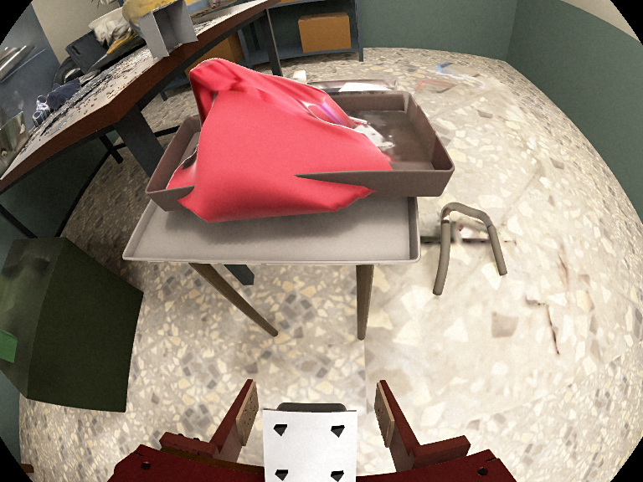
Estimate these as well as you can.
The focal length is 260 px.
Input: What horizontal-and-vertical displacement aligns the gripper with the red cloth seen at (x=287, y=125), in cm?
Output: You'd go 3.1cm to the left and 21.2cm up.
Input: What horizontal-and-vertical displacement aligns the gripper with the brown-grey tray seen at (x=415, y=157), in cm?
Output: You'd go 11.2cm to the right and 18.9cm up.
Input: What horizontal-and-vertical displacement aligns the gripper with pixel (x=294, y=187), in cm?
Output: You'd go 2.2cm to the left and 14.4cm up.
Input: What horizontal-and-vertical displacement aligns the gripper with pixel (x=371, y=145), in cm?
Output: You'd go 5.9cm to the right and 20.0cm up.
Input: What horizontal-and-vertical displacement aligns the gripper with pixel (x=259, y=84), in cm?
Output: You'd go 6.8cm to the left and 27.6cm up.
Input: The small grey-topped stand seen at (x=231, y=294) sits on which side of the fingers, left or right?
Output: Left, judging by the image.
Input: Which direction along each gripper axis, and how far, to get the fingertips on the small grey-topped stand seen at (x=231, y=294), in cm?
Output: Move 17.5cm to the left, 2.3cm down and 34.1cm forward.
